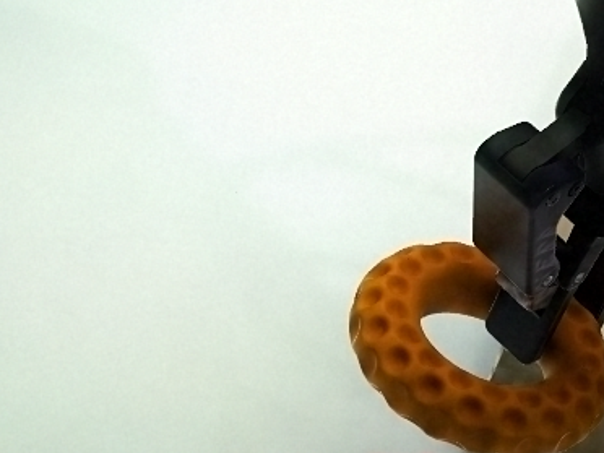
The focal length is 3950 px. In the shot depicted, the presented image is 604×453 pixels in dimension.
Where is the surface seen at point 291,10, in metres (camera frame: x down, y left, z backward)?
(-0.087, 0.004, -1.594)

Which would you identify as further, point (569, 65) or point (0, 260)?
point (569, 65)

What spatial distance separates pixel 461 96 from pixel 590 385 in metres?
0.351

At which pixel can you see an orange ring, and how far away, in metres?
(473, 289), 1.278 metres

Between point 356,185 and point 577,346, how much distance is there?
0.899 ft

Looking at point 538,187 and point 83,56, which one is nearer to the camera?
point 538,187

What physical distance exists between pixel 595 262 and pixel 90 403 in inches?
8.19

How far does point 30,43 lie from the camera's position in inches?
60.15

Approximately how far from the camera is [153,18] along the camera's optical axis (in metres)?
1.563

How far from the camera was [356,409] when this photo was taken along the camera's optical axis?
1.429 meters

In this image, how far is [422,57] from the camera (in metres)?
1.598

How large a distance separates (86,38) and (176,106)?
1.83 inches

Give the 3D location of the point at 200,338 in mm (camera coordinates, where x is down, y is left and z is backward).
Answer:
(41, 37, -1432)

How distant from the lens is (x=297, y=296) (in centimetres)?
146.5

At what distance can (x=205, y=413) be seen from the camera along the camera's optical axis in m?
1.403

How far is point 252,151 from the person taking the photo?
4.986 ft

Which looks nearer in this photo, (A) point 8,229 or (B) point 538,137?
(B) point 538,137

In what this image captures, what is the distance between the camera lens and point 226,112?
153.3 cm
